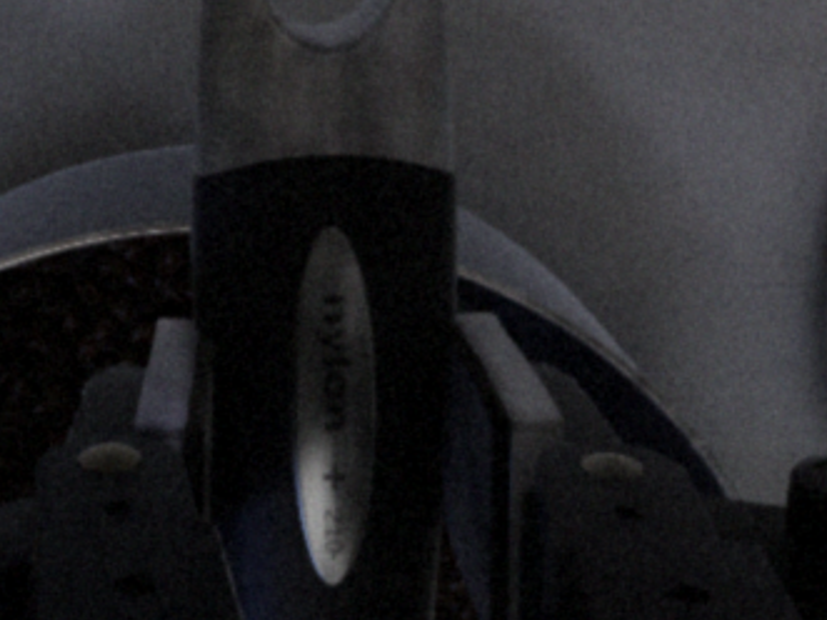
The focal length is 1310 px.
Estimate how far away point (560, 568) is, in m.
0.09
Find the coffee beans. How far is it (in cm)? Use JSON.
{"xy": [126, 281], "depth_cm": 35.6}
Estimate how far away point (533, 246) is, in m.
0.36
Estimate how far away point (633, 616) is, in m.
0.08
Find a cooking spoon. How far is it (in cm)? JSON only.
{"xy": [311, 373], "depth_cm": 13.6}
